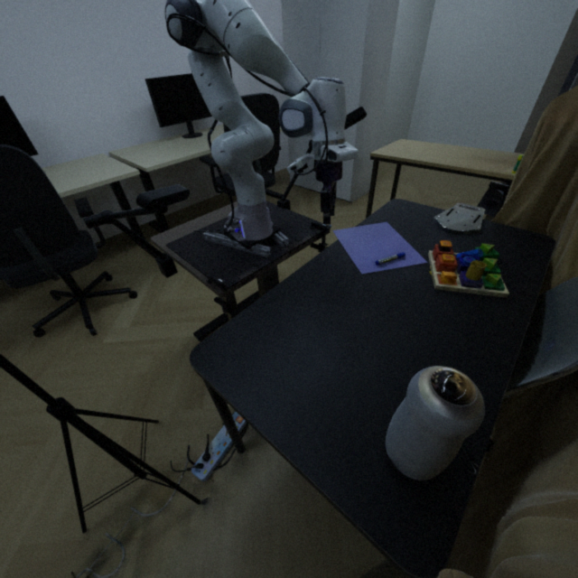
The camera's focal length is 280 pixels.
Input: Which is farther away in this picture, the lavender paper sheet at <384, 240> or the spot at <330, 419>?
Output: The lavender paper sheet at <384, 240>.
Input: Would you say the cream wooden puzzle board at <433, 272> sits under 42 cm away from the camera? (Y/N)
Output: N.
Input: What is the true 3D distance from the cream wooden puzzle board at <433, 272> to the silver metal plate at <461, 217>? Round it.
Output: About 46 cm.
